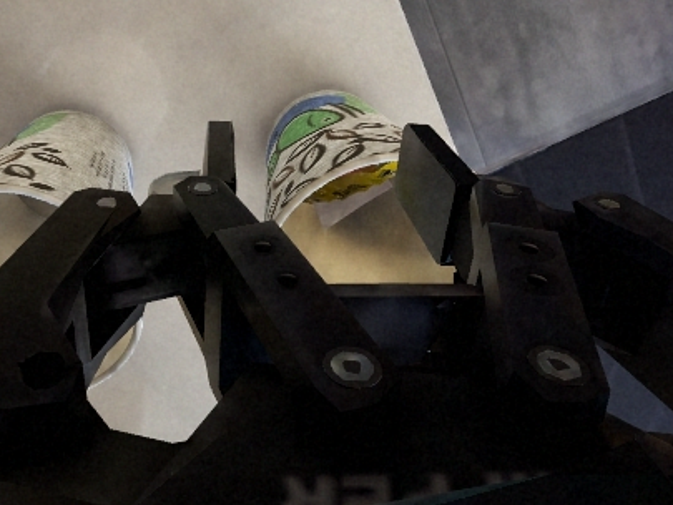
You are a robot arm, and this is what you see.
(1) In this picture, how far from the camera is the point at <50, 465>? (in mm)
Solution: It's 75 millimeters away.
(2) How far does the point at <501, 93> sit from the point at <585, 274>? (in mm)
Solution: Straight line: 1207 millimeters.
(3) Find the distance between the point at <585, 274> and the camera. (in mm)
Solution: It's about 135 millimeters away.
(4) is the point at <231, 186> further away than 53 millimeters from cam
(Y/N)
Solution: Y
(5) Is the point at <667, 436> nearer the camera than the point at <537, 68>, or is it the reverse?
Solution: The point at <667, 436>, by the look of it.
